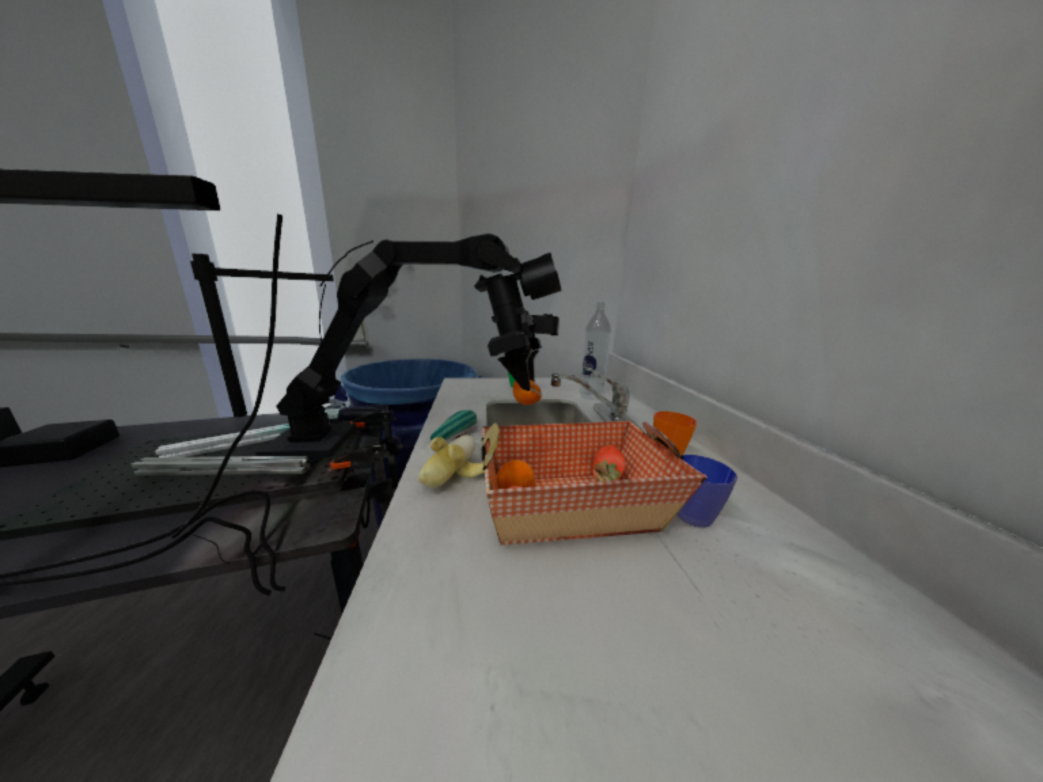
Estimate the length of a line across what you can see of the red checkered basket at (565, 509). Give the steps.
Physical size ≈ 26.8 cm
Opposite edges: (486, 485), (693, 468)
Size in the image = sqrt((693 - 486)^2 + (485 - 468)^2) = 208 px
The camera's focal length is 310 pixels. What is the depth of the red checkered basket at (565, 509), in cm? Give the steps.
Distance = focal length * physical size / size in the image = 310 * 26.8 / 208 = 39.9 cm
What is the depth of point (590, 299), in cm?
121.3
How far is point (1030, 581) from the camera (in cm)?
27.9
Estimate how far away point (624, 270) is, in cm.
110.4
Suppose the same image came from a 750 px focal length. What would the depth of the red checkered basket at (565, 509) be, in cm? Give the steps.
Distance = focal length * physical size / size in the image = 750 * 26.8 / 208 = 96.6 cm
